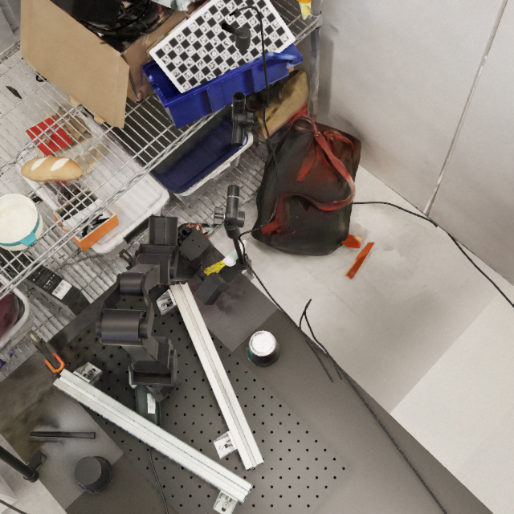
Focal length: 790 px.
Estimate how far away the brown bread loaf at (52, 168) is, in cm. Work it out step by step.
Actual span ≈ 14.3 cm
Edge pixels: (20, 170), (81, 167)
Span in pixels = √((81 − 20)² + (170 − 167)²) = 61 px
Depth = focal length × actual span / span in pixels = 790 × 14.3 / 61 = 185.2 cm
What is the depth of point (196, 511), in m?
1.567
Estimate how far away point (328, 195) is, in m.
2.504
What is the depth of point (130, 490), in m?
1.599
